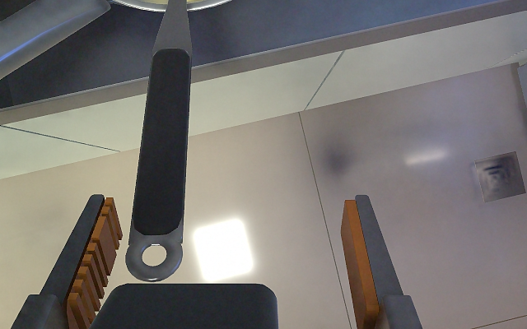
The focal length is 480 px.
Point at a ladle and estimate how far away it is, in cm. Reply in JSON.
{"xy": [169, 99], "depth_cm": 22.6}
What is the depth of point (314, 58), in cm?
55.5
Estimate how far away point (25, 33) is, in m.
0.253
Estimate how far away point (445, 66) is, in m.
0.846
